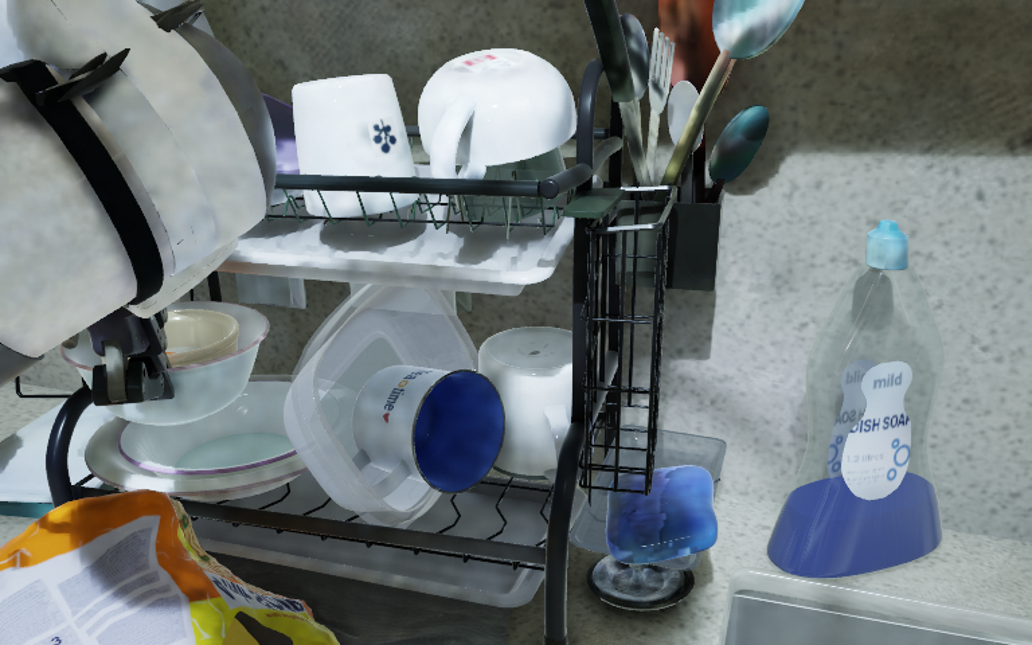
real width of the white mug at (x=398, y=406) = 122 mm
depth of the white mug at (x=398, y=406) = 651 mm
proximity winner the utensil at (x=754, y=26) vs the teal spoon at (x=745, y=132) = the utensil
